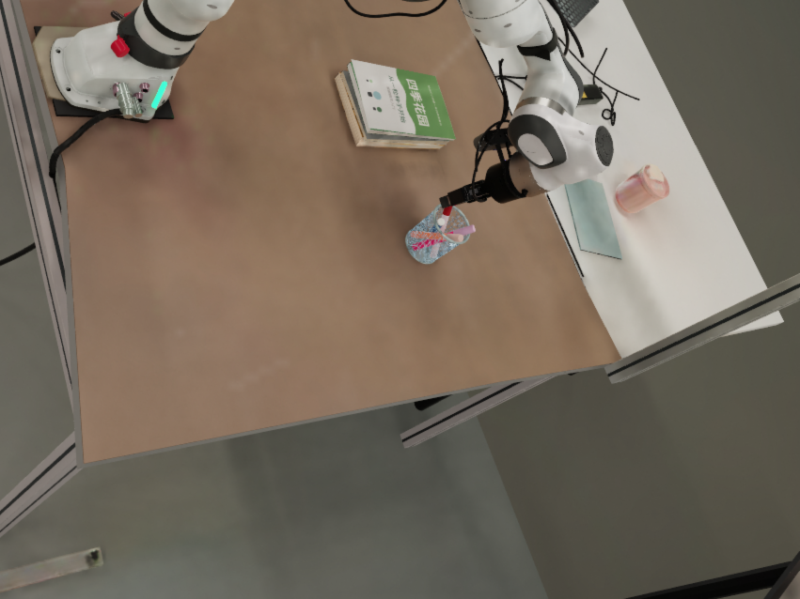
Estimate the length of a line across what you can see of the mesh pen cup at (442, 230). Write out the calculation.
Real span ≈ 13.4 cm
Edges: (413, 257), (463, 213)
Span in pixels = √((463 - 413)² + (257 - 213)²) = 67 px
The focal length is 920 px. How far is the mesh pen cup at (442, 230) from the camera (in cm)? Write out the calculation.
Depth = focal length × real span / span in pixels = 920 × 13.4 / 67 = 184.0 cm
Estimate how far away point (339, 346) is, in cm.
166.4
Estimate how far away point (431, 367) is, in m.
1.757
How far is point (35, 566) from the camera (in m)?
1.893
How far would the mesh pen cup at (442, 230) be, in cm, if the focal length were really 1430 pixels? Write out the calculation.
Depth = focal length × real span / span in pixels = 1430 × 13.4 / 67 = 286.0 cm
